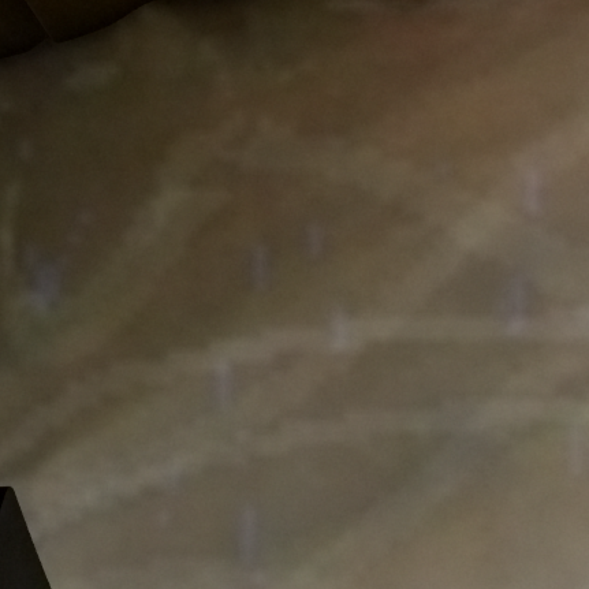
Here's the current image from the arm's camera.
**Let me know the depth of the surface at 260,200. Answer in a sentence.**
From the lens, the surface at 260,200 is about 22.2 inches away.

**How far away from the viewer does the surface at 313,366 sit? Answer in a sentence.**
The image puts the surface at 313,366 at a depth of 20.3 inches.

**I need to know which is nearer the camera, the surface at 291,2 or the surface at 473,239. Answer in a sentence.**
Checking the surface at 291,2 against the surface at 473,239, the one with less depth is the surface at 473,239.

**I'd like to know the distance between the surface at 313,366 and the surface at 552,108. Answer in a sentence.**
As the crow flies, the surface at 313,366 to the surface at 552,108 is 5.8 inches.

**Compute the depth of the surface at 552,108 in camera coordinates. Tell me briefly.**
The depth of the surface at 552,108 is 21.0 inches.

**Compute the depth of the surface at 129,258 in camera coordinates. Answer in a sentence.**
Relative to the camera, the surface at 129,258 sits at a depth of 22.6 inches.

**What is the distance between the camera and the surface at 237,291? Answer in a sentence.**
The range from the camera to the surface at 237,291 is 21.4 inches.

